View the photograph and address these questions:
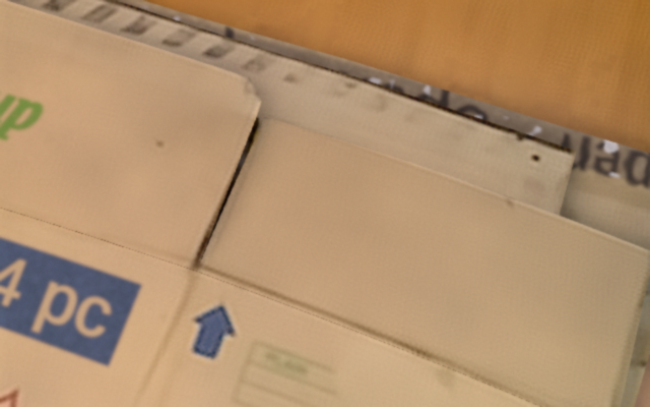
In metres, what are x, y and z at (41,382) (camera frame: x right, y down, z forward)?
(-0.121, 0.076, 0.630)

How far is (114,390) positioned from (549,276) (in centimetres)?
20.5

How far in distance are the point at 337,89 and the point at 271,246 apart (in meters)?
0.094

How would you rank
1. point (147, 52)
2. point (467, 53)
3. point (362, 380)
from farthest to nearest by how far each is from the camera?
point (467, 53) > point (147, 52) > point (362, 380)

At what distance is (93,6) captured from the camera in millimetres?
722

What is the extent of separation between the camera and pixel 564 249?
27.17 inches

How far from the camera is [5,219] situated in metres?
0.662

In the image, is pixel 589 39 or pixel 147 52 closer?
pixel 147 52

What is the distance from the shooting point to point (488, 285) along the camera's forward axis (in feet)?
2.209

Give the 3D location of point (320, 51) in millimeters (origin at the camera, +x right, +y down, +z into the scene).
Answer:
(-2, -77, 752)

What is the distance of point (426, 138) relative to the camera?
27.86 inches

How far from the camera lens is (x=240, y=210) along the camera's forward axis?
67.3 cm

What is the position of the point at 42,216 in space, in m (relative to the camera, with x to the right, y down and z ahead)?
(-0.126, 0.006, 0.663)

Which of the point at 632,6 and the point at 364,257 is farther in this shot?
the point at 632,6

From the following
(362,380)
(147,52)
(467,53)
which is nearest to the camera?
(362,380)

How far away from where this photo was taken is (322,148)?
69.9 cm

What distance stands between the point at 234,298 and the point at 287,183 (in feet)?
0.216

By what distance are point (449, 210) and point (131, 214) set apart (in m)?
0.147

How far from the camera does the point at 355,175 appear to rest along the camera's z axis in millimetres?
693

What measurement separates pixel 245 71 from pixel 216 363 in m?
0.153

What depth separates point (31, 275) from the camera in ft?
2.133

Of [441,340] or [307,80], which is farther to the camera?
[307,80]

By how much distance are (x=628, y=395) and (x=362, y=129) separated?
6.90 inches
